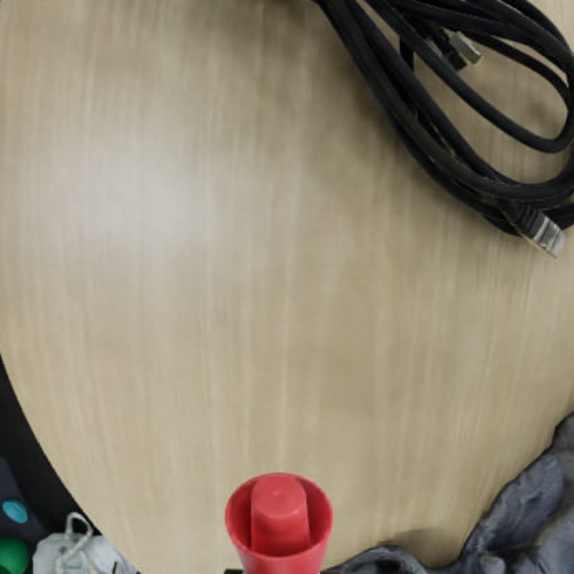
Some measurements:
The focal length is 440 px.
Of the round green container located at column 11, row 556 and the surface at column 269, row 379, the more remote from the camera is the round green container located at column 11, row 556.
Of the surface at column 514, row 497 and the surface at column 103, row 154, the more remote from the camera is the surface at column 514, row 497.
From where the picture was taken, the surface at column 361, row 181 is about 7 in away.
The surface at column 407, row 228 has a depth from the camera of 7 in.
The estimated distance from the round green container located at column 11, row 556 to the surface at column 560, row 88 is 69 in.
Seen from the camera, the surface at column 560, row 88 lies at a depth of 6 in.
